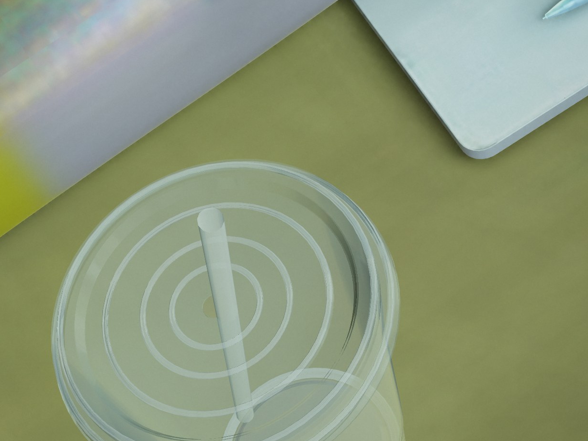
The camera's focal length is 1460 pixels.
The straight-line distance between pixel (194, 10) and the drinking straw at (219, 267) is 18 cm.
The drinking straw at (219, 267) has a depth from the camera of 34 cm.
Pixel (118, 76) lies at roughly 50 cm from the camera.
